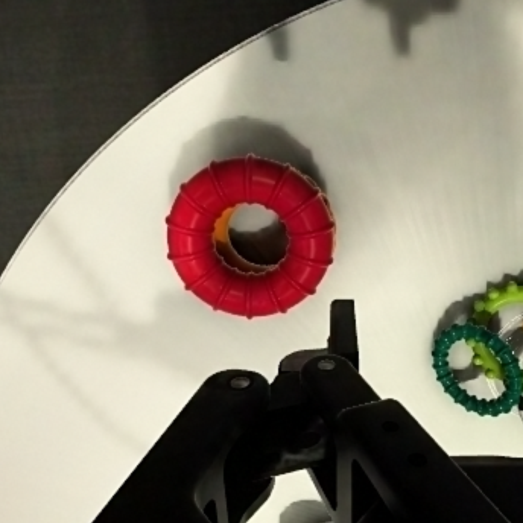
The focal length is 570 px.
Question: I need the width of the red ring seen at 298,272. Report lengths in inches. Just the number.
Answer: 4

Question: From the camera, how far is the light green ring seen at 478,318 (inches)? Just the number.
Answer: 14

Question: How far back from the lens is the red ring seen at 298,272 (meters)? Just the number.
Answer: 0.31

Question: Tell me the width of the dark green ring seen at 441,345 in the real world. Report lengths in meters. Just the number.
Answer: 0.06

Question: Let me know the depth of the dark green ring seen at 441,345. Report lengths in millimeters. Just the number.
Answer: 370

